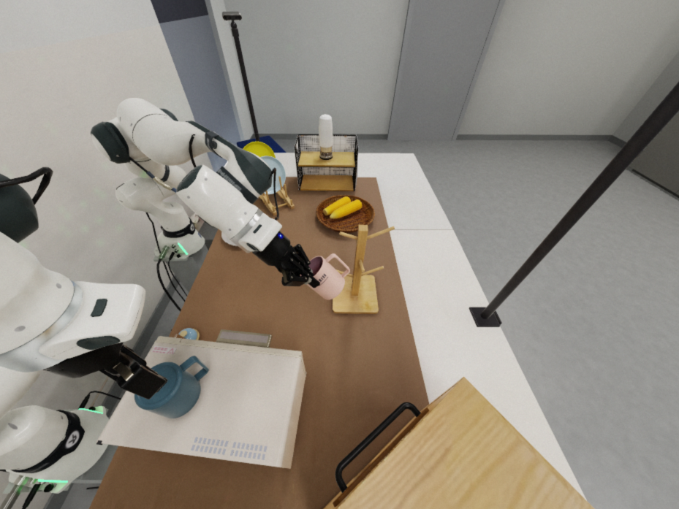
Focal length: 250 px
Could you figure out which of the spot at 118,144 and the wooden mug stand seen at 357,301 is farther away? -> The wooden mug stand seen at 357,301
does the spot at 150,140 sit further than 81 centimeters away from the lens
True or false? -> False
Judging from the image, how far is the spot at 150,140 from the white toaster oven seen at 264,377? [cm] -> 59.1 centimeters
depth of the wooden shelf seen at 319,169
[cm] -> 145.6 centimeters
If I drew a straight line from the blue mug seen at 171,404 to the pink mug seen at 328,288, how long would it be? [cm] -> 37.9 centimeters
